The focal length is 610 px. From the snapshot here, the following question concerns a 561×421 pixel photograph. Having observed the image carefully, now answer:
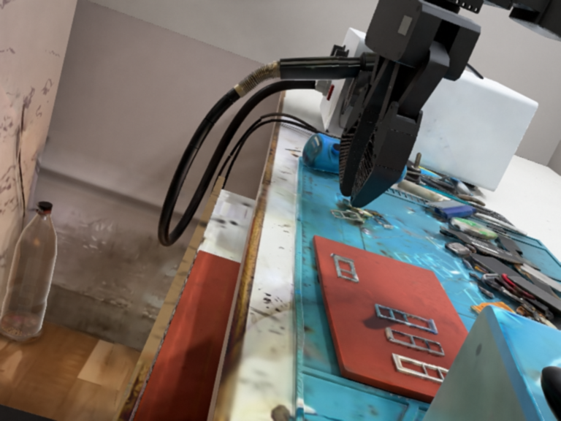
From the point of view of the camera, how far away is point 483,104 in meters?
0.788

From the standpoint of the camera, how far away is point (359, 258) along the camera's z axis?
462 millimetres

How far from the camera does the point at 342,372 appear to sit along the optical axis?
1.034 ft

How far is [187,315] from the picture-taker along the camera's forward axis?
0.402 meters

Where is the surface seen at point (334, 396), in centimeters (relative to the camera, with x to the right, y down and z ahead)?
(2.7, 9.1, 30.2)

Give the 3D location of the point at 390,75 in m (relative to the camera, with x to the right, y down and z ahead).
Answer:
(0.092, -0.112, 0.511)

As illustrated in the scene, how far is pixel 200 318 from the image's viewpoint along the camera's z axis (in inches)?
15.92

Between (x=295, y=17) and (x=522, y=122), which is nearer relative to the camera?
(x=522, y=122)

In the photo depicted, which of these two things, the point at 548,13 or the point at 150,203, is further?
the point at 150,203

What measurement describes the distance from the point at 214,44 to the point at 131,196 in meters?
0.394

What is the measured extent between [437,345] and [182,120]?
1.052 m

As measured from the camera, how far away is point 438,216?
665 millimetres

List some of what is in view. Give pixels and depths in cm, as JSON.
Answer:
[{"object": "black heat gun hose", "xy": [199, 134], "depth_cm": 76.7}, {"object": "plastic bottle", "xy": [28, 325], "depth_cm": 141.5}]

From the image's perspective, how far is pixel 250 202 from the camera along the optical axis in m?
0.640

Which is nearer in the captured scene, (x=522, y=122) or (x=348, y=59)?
(x=348, y=59)

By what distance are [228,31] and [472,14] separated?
0.501 meters

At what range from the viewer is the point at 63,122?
135.0cm

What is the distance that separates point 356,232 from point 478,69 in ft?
2.918
